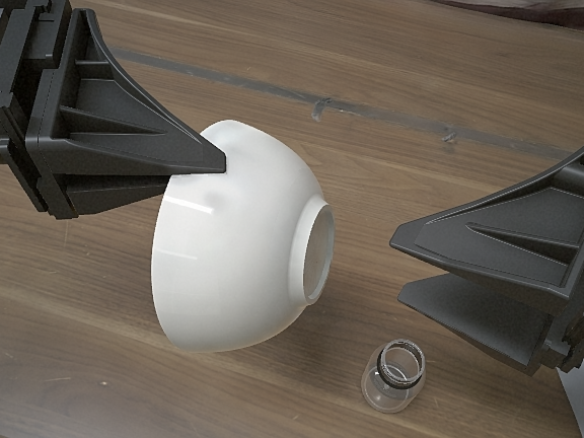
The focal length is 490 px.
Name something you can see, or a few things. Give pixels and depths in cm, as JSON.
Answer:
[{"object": "white bowl", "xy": [279, 254], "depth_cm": 24.9}, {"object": "clear bottle", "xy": [386, 389], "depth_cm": 38.5}]

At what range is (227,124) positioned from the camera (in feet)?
0.91

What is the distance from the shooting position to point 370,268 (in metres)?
0.51

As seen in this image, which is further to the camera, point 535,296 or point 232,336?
point 232,336

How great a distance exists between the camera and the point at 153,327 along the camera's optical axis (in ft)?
1.54

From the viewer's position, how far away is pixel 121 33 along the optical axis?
2.328 ft

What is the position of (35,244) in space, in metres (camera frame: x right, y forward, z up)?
(-0.262, 0.518, -0.027)

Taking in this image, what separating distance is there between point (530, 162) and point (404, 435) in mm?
362

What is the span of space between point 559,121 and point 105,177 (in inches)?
23.28

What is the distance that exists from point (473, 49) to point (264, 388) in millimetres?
560

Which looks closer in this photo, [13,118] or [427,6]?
[13,118]

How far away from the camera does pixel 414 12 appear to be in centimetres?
75.4

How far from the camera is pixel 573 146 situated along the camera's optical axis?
0.61m

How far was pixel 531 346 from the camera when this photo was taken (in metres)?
0.27

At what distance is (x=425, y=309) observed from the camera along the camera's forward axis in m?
0.29

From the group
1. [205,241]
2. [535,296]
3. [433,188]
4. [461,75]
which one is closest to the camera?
[535,296]

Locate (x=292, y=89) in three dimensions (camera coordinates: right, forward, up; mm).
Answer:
(1, 653, 171)

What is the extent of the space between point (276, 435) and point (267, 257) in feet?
0.78
